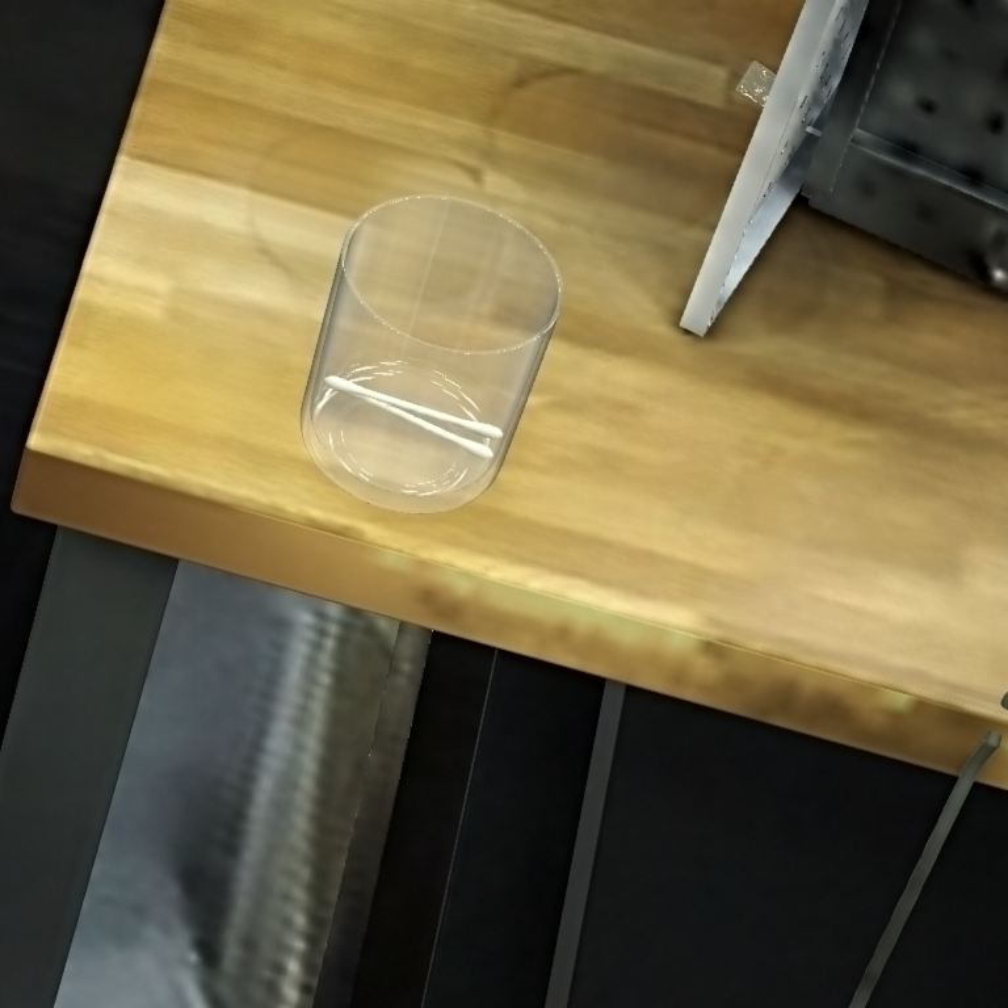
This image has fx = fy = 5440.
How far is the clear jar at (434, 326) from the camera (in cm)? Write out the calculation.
True span ≈ 12.5 cm
Edges: (375, 506), (476, 203)
Span in the image = sqrt((476 - 375)^2 + (506 - 203)^2) = 319 px
Depth = focal length * true span / span in the image = 5440 * 12.5 / 319 = 213.2 cm
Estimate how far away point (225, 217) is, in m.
2.244
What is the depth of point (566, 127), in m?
2.329
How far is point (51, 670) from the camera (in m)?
2.325
